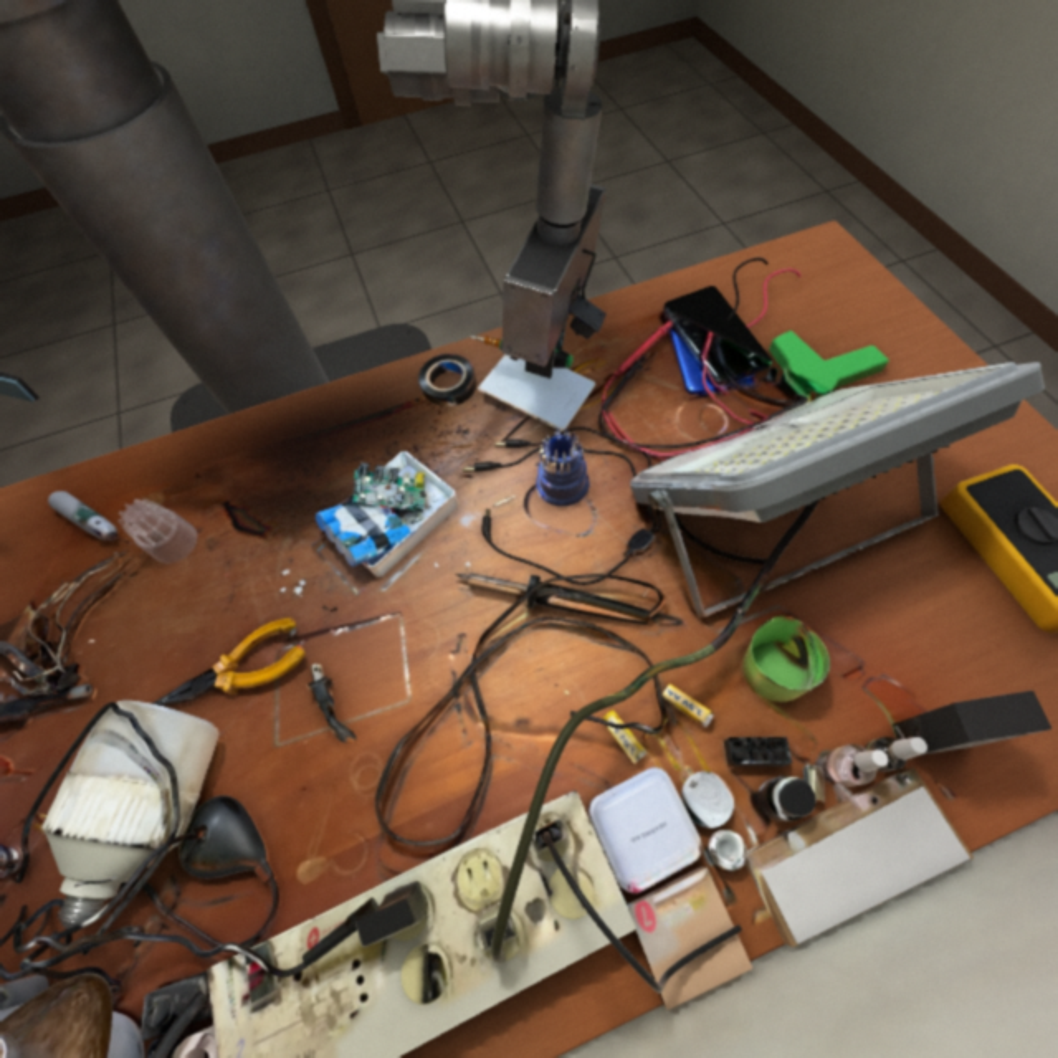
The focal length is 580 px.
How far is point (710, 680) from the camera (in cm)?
52.1
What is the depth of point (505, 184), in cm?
213.8
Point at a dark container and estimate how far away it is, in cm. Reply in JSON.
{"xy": [779, 792], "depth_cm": 43.5}
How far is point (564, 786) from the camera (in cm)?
48.7
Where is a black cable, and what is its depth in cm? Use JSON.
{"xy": [480, 660], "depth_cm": 53.0}
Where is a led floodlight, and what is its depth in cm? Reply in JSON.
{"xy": [749, 476], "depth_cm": 40.0}
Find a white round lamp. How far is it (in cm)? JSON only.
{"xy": [113, 817], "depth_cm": 41.5}
